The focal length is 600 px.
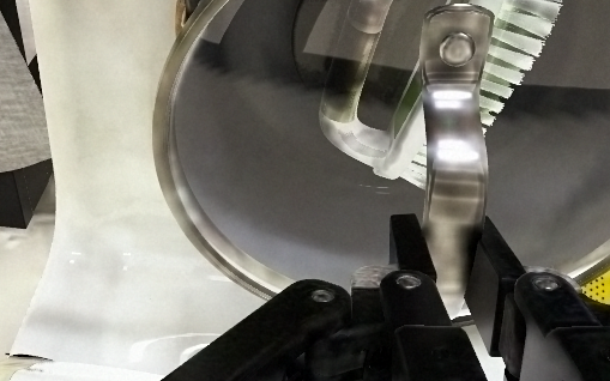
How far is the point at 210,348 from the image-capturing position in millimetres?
103

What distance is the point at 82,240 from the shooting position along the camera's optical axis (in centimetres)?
37.6

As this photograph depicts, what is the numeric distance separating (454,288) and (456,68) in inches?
2.29

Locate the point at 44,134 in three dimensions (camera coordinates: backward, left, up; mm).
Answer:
(-568, 242, 52)

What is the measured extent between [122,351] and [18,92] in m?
0.30

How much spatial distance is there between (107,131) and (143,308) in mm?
108

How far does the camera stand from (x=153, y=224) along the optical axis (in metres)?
0.39

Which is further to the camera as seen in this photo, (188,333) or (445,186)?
(188,333)

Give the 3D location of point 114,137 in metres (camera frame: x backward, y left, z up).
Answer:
(-0.347, 0.109, 0.031)

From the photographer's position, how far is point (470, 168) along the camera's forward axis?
5.59 inches

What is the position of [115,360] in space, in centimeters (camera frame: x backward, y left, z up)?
(-34.4, 10.6, -9.5)

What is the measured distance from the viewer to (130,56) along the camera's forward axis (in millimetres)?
314

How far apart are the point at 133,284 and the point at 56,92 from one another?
0.418 ft

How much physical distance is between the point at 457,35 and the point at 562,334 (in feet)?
0.24

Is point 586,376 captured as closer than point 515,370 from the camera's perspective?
Yes

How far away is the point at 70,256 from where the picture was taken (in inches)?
14.64

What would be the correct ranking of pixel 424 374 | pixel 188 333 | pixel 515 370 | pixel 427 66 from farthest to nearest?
pixel 188 333 → pixel 427 66 → pixel 515 370 → pixel 424 374

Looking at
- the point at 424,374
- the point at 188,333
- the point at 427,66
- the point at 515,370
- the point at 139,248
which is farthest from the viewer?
the point at 139,248

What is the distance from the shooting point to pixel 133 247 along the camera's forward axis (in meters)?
0.39

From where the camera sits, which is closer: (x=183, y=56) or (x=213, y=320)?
(x=183, y=56)

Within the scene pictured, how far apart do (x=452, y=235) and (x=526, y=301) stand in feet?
0.10

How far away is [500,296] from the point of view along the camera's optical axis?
0.436ft

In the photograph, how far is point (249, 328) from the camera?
4.28 inches
